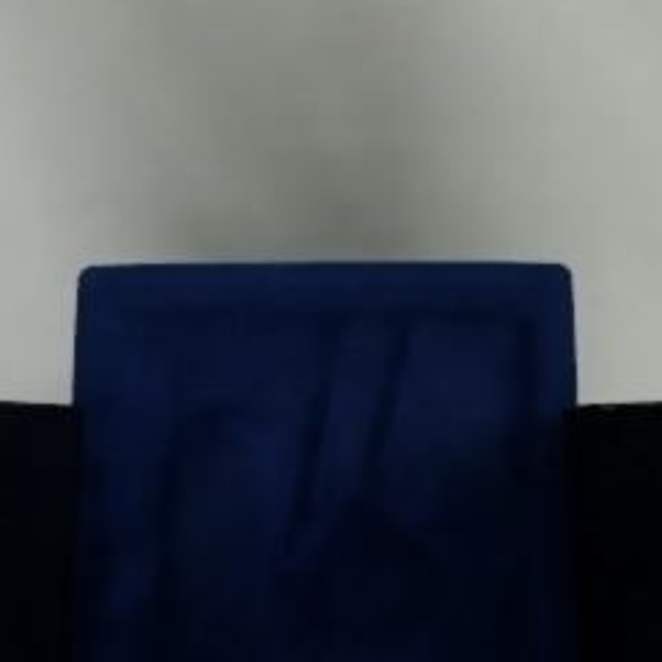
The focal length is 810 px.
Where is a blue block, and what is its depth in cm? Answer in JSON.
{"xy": [410, 501], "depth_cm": 8.3}
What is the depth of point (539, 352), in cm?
8.5
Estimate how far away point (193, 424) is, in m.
0.085
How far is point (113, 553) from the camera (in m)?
0.083
